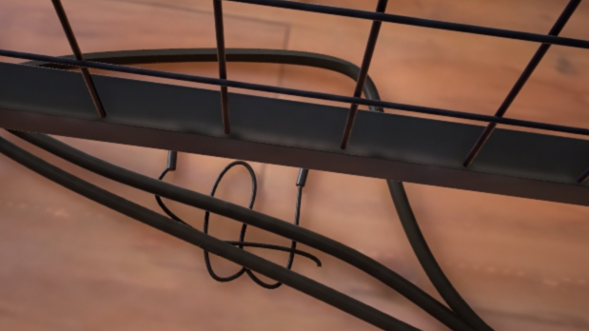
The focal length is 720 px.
Measured from the camera, the black wire grid rack seen at [309, 133] is 403 mm away.
The thin black cord seen at [233, 277] lies at a distance from the black cable seen at [460, 323] of about 147 mm.
The distance from the camera to point [156, 85] comes out to 411 mm.
In camera coordinates, the thin black cord seen at [233, 277] has a depth of 466 mm.
Of the black cable seen at [460, 323] and point [238, 53], the shallower in depth is the black cable seen at [460, 323].
The Euclidean distance from the black wire grid rack seen at [309, 133] to point [452, 286] measures 146 mm.
From the look of it, point [452, 286] is 462 mm from the camera.
